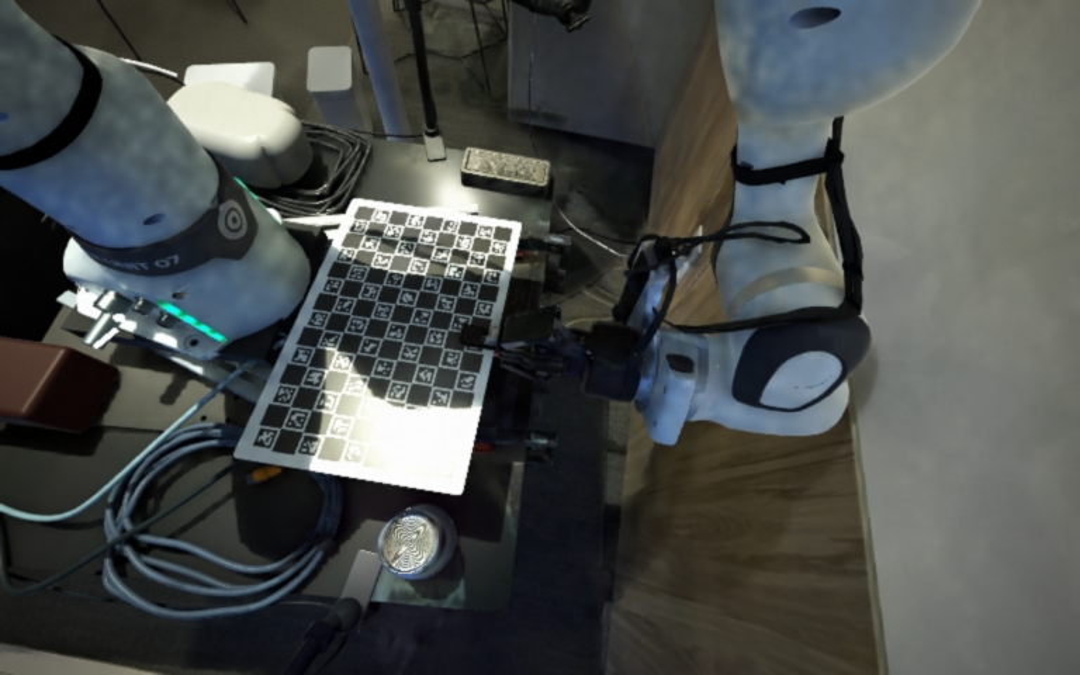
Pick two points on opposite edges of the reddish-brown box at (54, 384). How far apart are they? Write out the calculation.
True size: about 8.0 cm
Edge pixels: (49, 428), (60, 346)
Size in pixels = sqrt((60 - 49)^2 + (428 - 346)^2) = 83 px
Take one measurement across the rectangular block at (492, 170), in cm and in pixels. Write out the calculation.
True size: about 12.6 cm
Edge pixels: (461, 165), (548, 181)
Size in pixels = sqrt((548 - 461)^2 + (181 - 165)^2) = 88 px
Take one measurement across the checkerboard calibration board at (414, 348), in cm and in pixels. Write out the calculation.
True size: about 19.9 cm
Edge pixels: (295, 322), (490, 365)
Size in pixels = sqrt((490 - 295)^2 + (365 - 322)^2) = 200 px
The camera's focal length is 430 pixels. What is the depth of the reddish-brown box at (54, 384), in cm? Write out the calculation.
Depth = focal length * true size / size in pixels = 430 * 8.0 / 83 = 41.4 cm
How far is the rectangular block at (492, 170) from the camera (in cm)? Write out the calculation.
Depth = focal length * true size / size in pixels = 430 * 12.6 / 88 = 61.6 cm
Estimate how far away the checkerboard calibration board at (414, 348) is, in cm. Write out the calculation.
Depth = focal length * true size / size in pixels = 430 * 19.9 / 200 = 42.8 cm
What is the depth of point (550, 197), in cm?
64.4
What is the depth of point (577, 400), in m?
1.34
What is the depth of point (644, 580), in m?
0.92
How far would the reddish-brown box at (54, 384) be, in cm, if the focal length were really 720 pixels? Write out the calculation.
Depth = focal length * true size / size in pixels = 720 * 8.0 / 83 = 69.4 cm
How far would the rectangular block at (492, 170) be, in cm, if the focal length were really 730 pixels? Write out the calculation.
Depth = focal length * true size / size in pixels = 730 * 12.6 / 88 = 104.5 cm
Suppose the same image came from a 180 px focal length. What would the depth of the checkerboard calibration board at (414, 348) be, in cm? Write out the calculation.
Depth = focal length * true size / size in pixels = 180 * 19.9 / 200 = 17.9 cm
